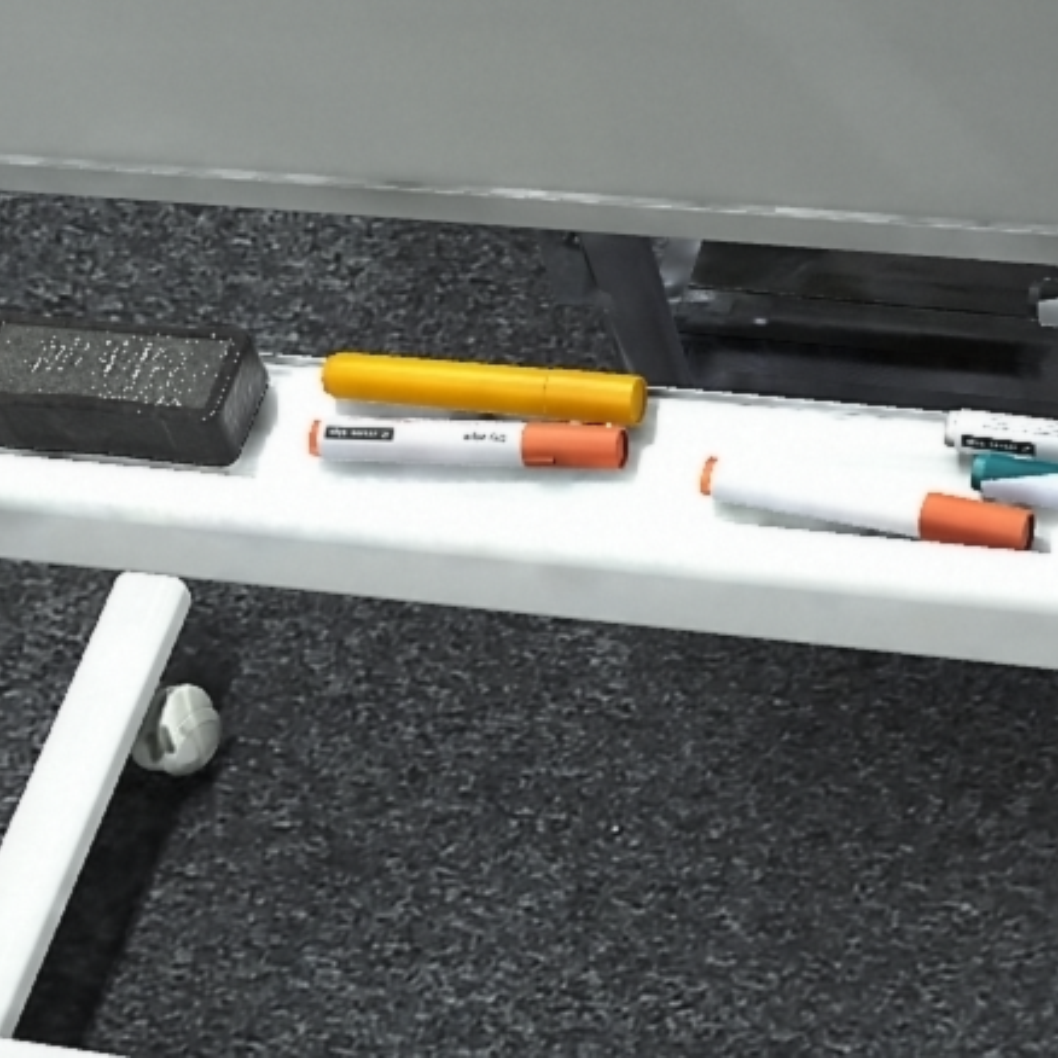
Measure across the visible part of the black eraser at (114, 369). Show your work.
Real size ≈ 5.7 cm
Edges: (107, 455), (119, 321)
Size in the image = √((119 − 107)² + (455 − 321)²) = 135 px
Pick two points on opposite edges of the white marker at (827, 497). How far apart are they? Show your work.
Real size ≈ 9.2 cm
Edges: (701, 475), (919, 514)
Size in the image = √((919 − 701)² + (514 − 475)²) = 221 px
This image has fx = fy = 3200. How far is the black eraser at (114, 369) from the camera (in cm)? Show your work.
Distance = focal length × real size ÷ size in the image = 3200 × 5.7 ÷ 135 = 135.1 cm
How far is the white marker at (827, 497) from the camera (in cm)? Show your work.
Distance = focal length × real size ÷ size in the image = 3200 × 9.2 ÷ 221 = 133.2 cm
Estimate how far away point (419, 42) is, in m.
1.055
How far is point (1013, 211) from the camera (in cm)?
105.3
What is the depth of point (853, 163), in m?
1.052
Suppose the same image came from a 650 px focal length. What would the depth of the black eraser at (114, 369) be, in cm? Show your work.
Distance = focal length × real size ÷ size in the image = 650 × 5.7 ÷ 135 = 27.4 cm
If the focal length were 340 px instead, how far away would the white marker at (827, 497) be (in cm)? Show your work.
Distance = focal length × real size ÷ size in the image = 340 × 9.2 ÷ 221 = 14.2 cm
